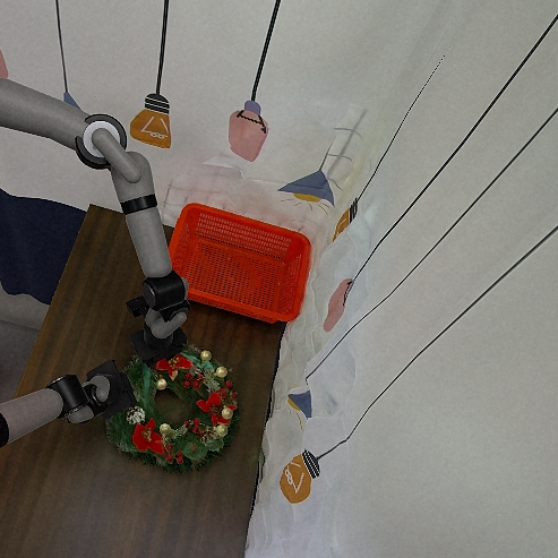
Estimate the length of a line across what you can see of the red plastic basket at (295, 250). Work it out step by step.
Physical span ≈ 24.0 cm
Edges: (225, 310), (251, 218)
Apparent span = sqrt((251 - 225)^2 + (310 - 218)^2) = 96 px
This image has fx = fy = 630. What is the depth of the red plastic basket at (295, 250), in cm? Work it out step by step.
Depth = focal length * physical span / apparent span = 630 * 24.0 / 96 = 157.5 cm
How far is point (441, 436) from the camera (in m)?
0.56
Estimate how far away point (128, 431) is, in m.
1.35
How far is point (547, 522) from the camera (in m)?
0.43
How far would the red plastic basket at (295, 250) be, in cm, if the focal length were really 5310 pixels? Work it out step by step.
Depth = focal length * physical span / apparent span = 5310 * 24.0 / 96 = 1327.5 cm
